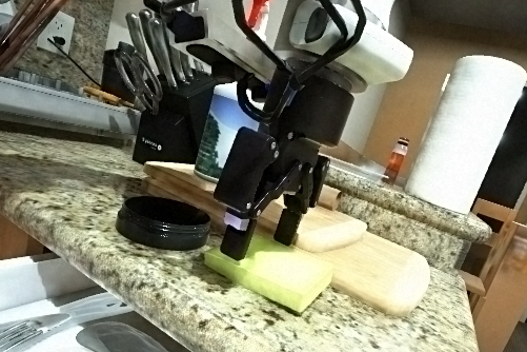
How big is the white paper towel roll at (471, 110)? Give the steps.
Real size: about 28.1 cm
Edge pixels: (431, 204), (495, 57)
Size in the image = sqrt((495 - 431)^2 + (204 - 57)^2) = 160 px
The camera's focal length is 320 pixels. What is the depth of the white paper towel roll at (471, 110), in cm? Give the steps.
Distance = focal length * real size / size in the image = 320 * 28.1 / 160 = 56.2 cm
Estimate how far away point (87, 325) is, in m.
0.36
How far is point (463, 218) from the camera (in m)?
0.59
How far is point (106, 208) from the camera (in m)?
0.37
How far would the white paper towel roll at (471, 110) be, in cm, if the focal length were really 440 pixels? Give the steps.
Distance = focal length * real size / size in the image = 440 * 28.1 / 160 = 77.3 cm
